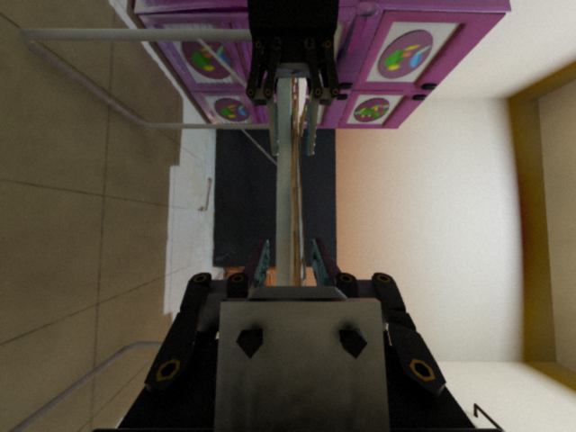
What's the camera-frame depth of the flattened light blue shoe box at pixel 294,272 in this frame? 0.166 m.
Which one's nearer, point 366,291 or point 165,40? Point 366,291.
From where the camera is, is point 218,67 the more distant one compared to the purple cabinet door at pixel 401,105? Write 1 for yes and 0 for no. 0
